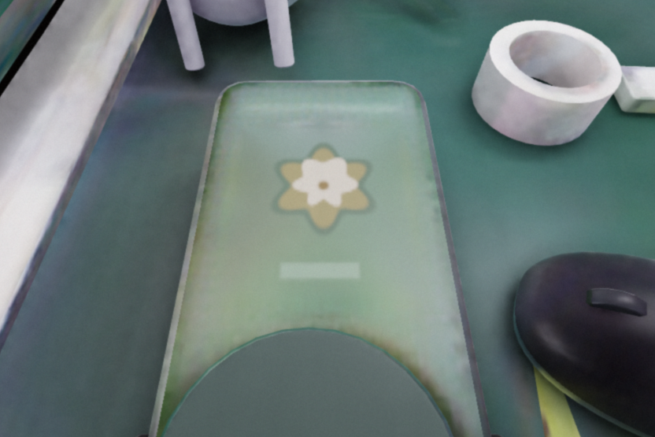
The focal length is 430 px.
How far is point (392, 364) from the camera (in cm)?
9.8
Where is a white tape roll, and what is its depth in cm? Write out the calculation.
Location: (527, 107)
Edge pixels: (484, 59), (602, 106)
Span in the image = √((602 − 484)² + (106 − 59)²) = 127 px
Real span ≈ 5.2 cm
Depth = focal length × real span ÷ span in the image = 430 × 5.2 ÷ 127 = 17.6 cm
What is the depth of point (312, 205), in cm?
12.5
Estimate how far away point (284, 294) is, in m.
0.110
